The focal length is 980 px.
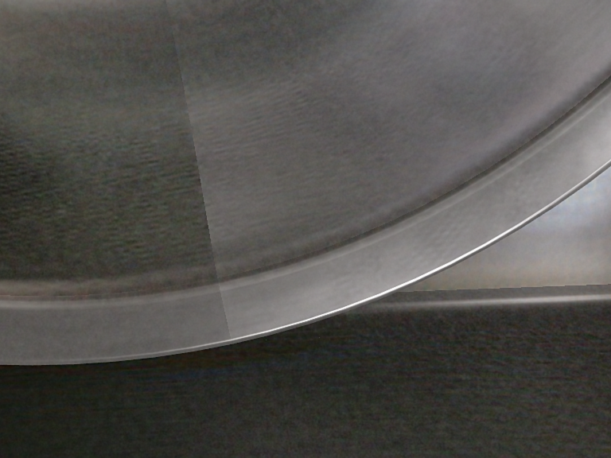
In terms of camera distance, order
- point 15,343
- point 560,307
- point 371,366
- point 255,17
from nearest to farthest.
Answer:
1. point 15,343
2. point 255,17
3. point 371,366
4. point 560,307

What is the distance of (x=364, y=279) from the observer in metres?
0.232

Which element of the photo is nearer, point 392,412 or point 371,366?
point 392,412

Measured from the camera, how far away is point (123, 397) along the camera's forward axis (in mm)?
294

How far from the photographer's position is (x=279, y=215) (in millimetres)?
238

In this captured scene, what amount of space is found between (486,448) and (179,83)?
0.136 meters

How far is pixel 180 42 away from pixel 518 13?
9.4 cm

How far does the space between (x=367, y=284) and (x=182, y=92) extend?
0.265 feet

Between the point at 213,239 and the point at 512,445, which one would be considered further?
the point at 512,445

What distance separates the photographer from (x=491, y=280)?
0.336 metres

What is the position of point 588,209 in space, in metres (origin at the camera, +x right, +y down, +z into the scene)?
(0.096, -0.007, 0.331)

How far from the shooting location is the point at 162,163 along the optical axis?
25.7 centimetres

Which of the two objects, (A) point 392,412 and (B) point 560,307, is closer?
(A) point 392,412

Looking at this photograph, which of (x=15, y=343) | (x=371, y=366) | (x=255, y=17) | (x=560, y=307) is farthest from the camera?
(x=560, y=307)

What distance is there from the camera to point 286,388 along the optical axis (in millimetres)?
301

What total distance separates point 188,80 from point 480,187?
9.3 centimetres

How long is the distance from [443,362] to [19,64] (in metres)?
0.159

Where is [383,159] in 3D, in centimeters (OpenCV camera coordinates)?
(1.9, -1.7, 24.0)

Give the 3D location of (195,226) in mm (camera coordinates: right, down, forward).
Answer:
(-27, -1, 240)

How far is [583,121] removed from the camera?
0.221 meters

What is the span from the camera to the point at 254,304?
0.231 m

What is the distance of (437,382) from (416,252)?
0.090 metres

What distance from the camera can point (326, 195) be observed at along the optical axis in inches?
9.40
